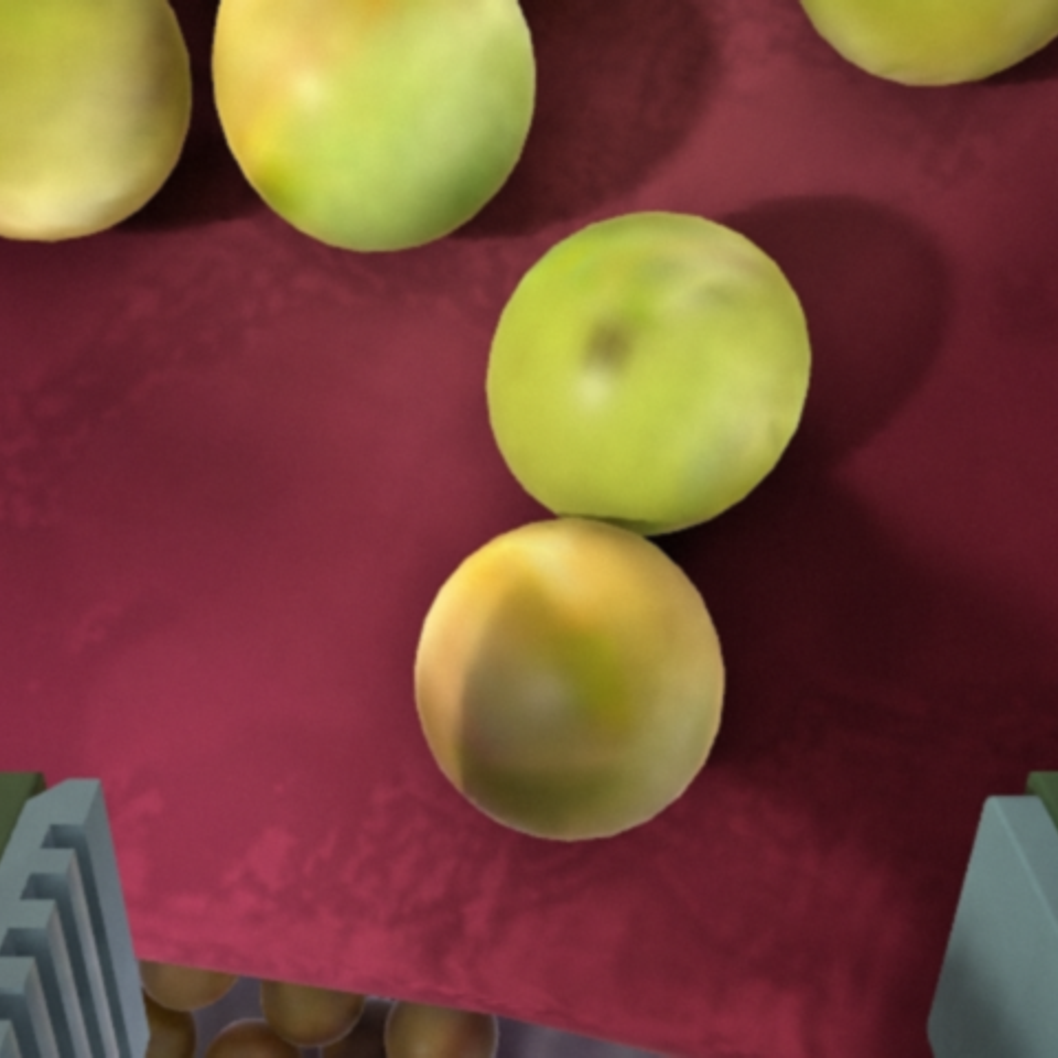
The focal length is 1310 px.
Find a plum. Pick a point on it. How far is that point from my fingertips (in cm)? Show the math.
Where the fingertips would meet: pixel (533, 917), depth: about 8.7 cm
Plum: pixel (541, 657), depth: about 11.4 cm
Forward = object depth - fingertip depth = 11.4 - 8.7 = 2.7 cm
Right of the fingertips: about 0.2 cm
Down from the fingertips: about -1.5 cm
Distance = sqrt(forward^2 + right^2 + down^2) = sqrt(2.7^2 + 0.2^2 + (-1.5)^2) = 3.1 cm
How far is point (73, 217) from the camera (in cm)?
12.9
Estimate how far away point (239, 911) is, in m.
0.14
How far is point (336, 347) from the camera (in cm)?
14.7
